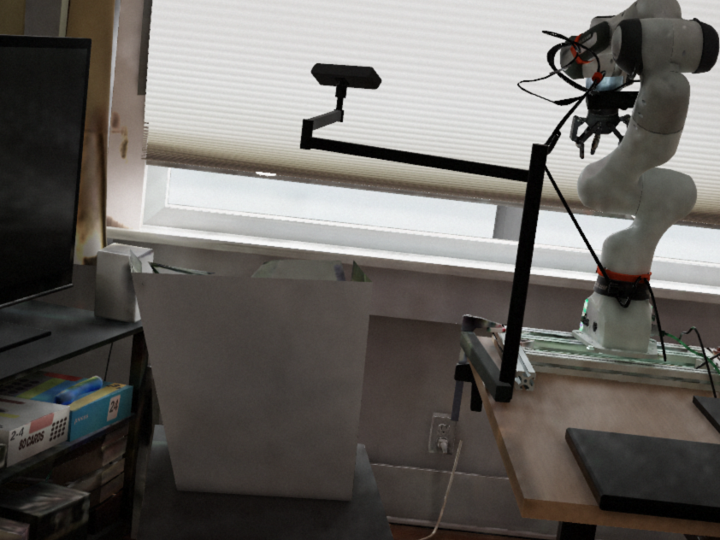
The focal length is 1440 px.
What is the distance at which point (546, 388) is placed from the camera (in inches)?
113.82

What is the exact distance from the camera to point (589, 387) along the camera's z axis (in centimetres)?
293.9

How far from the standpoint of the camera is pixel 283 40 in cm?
365.4

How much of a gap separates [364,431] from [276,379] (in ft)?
4.16

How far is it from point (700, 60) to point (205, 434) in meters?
1.25

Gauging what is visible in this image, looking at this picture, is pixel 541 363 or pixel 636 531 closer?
pixel 541 363

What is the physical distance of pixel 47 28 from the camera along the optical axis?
3.81m

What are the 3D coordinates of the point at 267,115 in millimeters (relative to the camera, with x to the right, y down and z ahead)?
(-240, -398, 3720)

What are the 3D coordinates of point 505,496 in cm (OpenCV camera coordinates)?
(41.3, 64.3, 406.7)

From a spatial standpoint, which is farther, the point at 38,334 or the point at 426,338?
the point at 426,338

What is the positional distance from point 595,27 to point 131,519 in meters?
1.72

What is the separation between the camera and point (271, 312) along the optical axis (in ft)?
9.14

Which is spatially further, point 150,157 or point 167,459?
point 150,157

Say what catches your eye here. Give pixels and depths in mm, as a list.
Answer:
- large black slab [707, 495]: 2251 mm
- wall socket [442, 421]: 3988 mm
- tapered grey container [298, 329]: 2804 mm

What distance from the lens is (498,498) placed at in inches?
160.13

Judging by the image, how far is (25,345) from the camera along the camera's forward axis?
3278mm

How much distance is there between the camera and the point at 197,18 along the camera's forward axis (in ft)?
11.94

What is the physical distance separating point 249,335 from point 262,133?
42.39 inches
